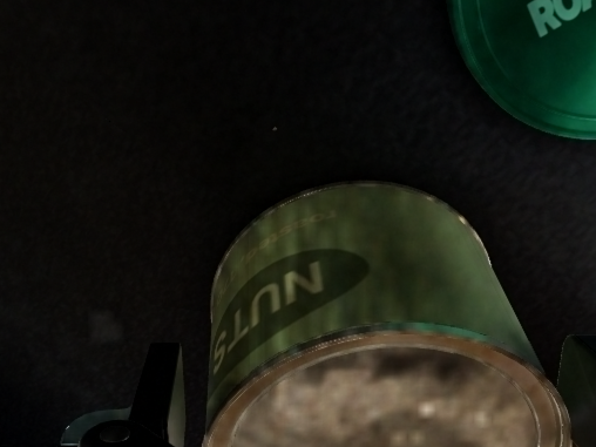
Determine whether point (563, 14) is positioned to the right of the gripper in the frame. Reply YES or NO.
YES
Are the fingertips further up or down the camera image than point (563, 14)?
In the camera image, the fingertips appear further down.
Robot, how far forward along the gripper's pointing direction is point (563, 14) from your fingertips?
Close to 16 millimetres.
